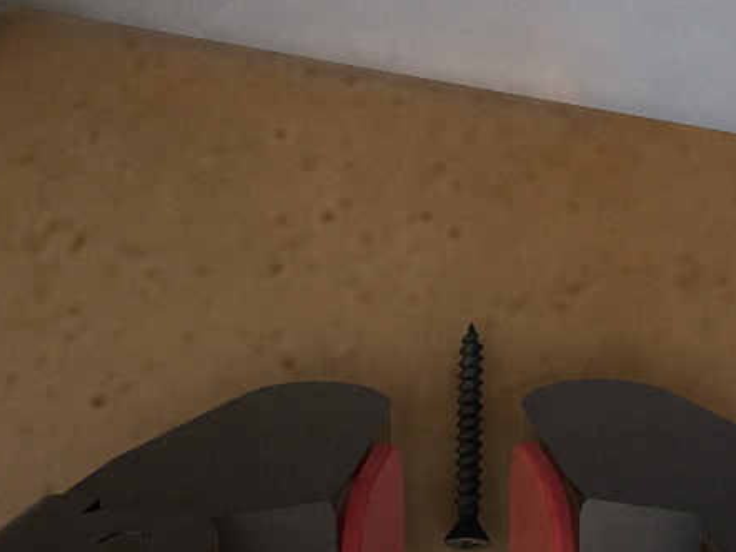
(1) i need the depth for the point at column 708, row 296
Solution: 24.0 cm.
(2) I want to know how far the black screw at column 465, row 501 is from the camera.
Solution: 22.2 cm.
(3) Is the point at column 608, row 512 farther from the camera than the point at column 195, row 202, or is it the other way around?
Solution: The point at column 195, row 202.
